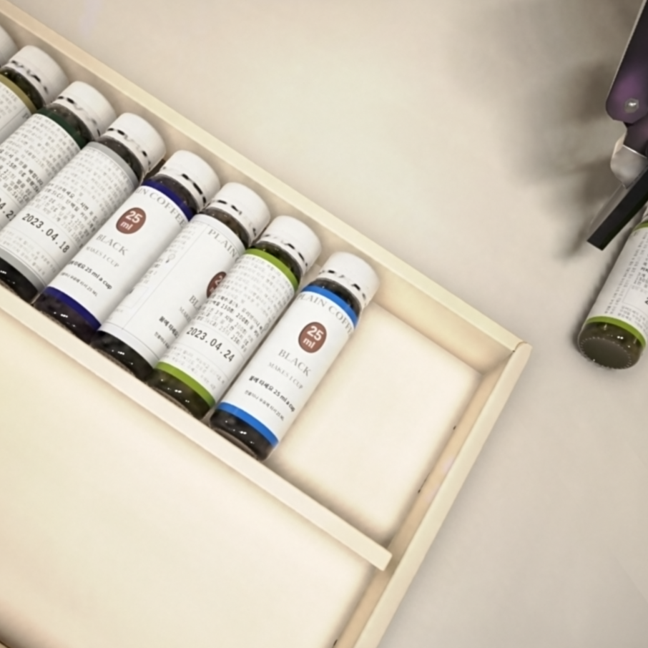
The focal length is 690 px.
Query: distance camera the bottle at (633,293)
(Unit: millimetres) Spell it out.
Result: Two hundred sixty-six millimetres
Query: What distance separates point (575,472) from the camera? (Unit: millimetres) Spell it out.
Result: Two hundred sixty millimetres
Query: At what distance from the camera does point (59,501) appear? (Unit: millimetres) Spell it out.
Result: Two hundred twenty-three millimetres
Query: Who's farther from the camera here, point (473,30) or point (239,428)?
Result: Point (473,30)
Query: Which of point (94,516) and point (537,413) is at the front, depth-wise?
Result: Point (94,516)
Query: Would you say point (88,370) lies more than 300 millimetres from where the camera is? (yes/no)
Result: No
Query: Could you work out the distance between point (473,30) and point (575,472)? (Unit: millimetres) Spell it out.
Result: Two hundred thirteen millimetres
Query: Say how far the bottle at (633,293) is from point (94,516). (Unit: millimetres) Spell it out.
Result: Two hundred twelve millimetres
